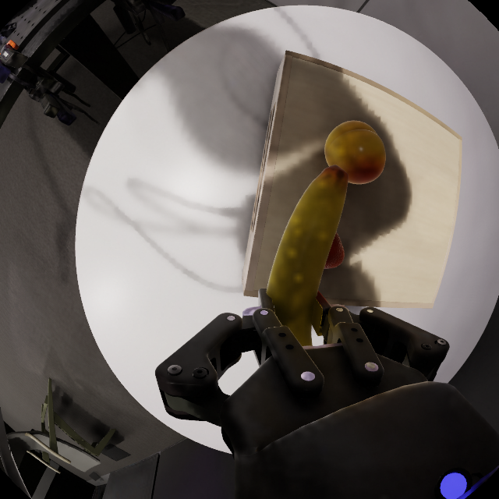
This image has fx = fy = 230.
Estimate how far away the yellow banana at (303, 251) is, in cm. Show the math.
Actual span ≈ 3.2 cm
Endpoints: (279, 246), (327, 257)
Apparent span = √((327 - 279)² + (257 - 246)²) = 49 px
Distance = focal length · actual span / apparent span = 230 · 3.2 / 49 = 15.0 cm
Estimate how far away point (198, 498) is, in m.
0.723
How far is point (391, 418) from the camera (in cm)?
2.9
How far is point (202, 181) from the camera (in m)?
0.262
